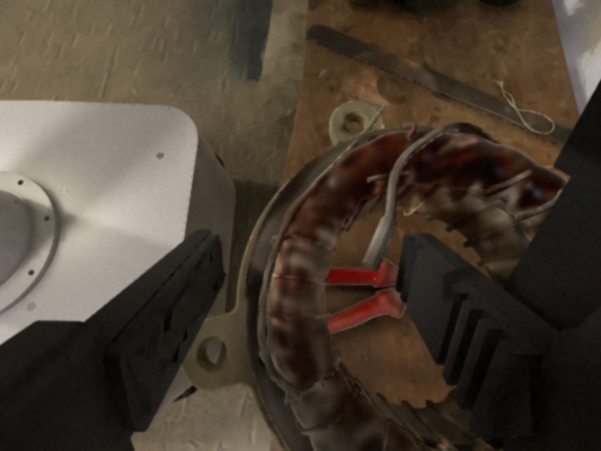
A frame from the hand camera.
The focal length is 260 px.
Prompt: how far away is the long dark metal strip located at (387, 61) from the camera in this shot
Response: 30.5 cm.

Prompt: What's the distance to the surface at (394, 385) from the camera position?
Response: 22.0 cm.

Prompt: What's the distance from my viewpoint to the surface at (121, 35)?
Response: 94.2 cm.

